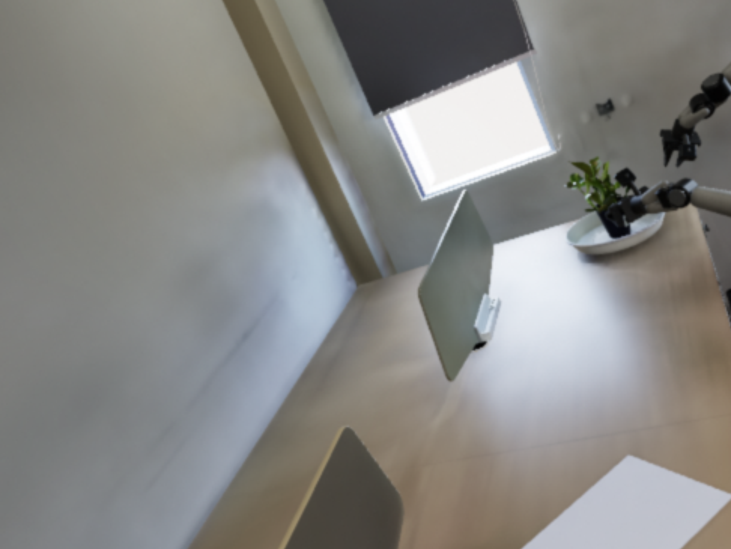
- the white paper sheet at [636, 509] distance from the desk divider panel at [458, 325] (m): 0.73
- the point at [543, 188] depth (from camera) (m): 2.70
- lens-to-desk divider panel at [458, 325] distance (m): 1.89
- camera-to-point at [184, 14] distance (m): 2.34
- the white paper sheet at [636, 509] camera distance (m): 1.23
